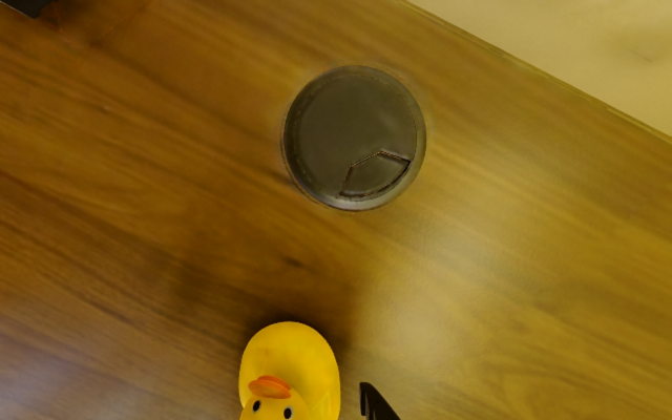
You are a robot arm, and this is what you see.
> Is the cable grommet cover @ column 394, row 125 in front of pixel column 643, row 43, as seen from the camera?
Yes
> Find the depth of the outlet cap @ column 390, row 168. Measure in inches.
Roughly 4.8 inches.
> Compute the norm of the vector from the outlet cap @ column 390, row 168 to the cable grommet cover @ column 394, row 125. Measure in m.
About 0.021 metres, straight-line.
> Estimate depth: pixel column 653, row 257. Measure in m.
It's about 0.124 metres away.
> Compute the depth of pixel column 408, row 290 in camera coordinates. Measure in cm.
It's 13.0 centimetres away.
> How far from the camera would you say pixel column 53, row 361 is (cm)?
The camera is 14.1 centimetres from pixel column 53, row 361.
